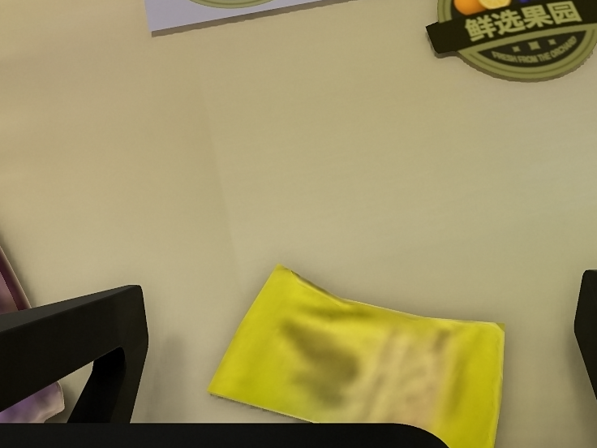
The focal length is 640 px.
### If the end effector should aim straight at the surface at (239, 10), what in-plane move is needed in centimetres?
Left 3.3 cm; up 5.1 cm

### How far apart sideways are the gripper tips and the surface at (267, 320), and in what direction in centimetres?
Left 2.0 cm

### Under 6 cm from my fingertips to the surface at (593, 40)?
No

### Along the line the hand is pointing, how far ahead of the fingertips does the surface at (239, 10) lie in centimetres?
8.6 cm

### I'd like to know the vertical offset, gripper frame, from my fingers' line to the surface at (267, 320). (in centimetres)
Down 0.9 cm

### From the fingertips, how far forward (along the gripper axis) is the surface at (267, 320) in centimetres?
0.9 cm

